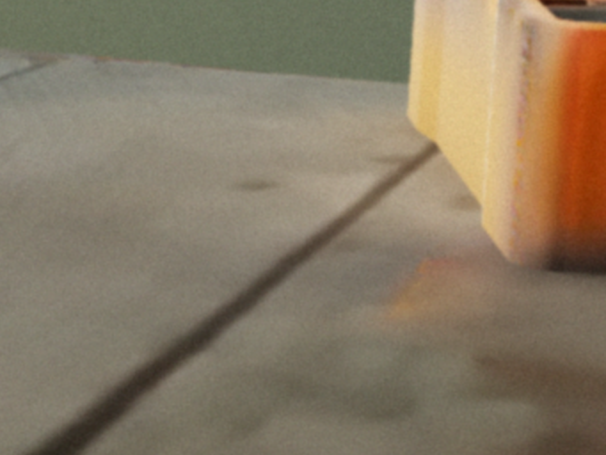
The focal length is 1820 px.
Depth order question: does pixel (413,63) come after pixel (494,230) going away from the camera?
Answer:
yes
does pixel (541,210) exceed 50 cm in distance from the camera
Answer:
no
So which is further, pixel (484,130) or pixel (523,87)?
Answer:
pixel (484,130)
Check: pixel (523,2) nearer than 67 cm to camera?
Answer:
yes
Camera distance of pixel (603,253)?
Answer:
26.6 cm
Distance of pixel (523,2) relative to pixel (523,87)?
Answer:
1.7 cm
